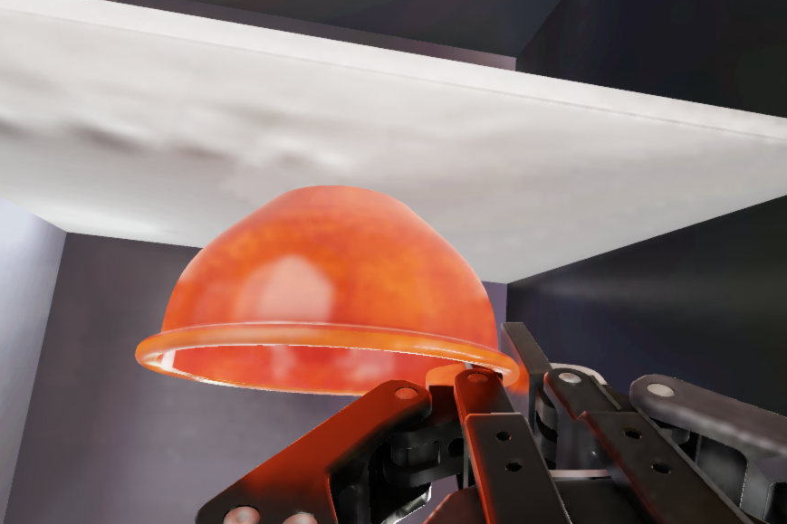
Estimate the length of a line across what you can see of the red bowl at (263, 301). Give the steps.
Real size ~ 8.0 cm
Opposite edges: (172, 290), (485, 290)
Apparent size = 485 - 172 = 313 px
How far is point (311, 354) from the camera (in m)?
0.201
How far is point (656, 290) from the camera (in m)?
0.205
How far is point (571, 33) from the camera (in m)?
0.305
